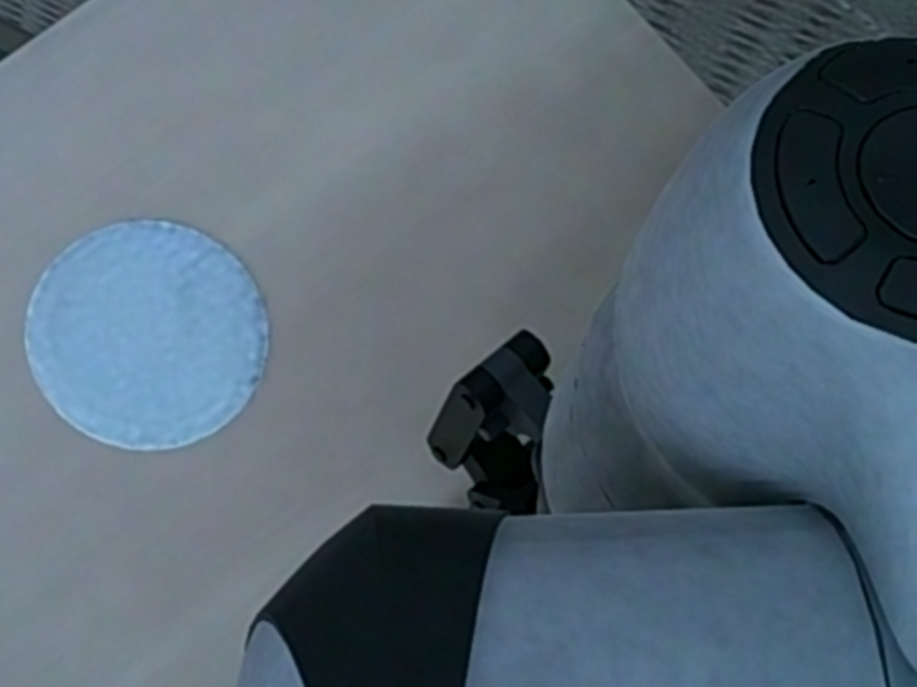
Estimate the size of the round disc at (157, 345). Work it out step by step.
Actual size ≈ 7.6 cm
Endpoints: (62, 250), (231, 419)
Apparent size = √((231 − 62)² + (419 − 250)²) = 239 px
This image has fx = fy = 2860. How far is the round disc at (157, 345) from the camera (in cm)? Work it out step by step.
Distance = focal length × actual size ÷ apparent size = 2860 × 7.6 ÷ 239 = 90.9 cm
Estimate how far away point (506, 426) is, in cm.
76.6
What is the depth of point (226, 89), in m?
0.93
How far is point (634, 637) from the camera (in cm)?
51.8
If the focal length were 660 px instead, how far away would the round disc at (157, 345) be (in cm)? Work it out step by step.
Distance = focal length × actual size ÷ apparent size = 660 × 7.6 ÷ 239 = 21.0 cm
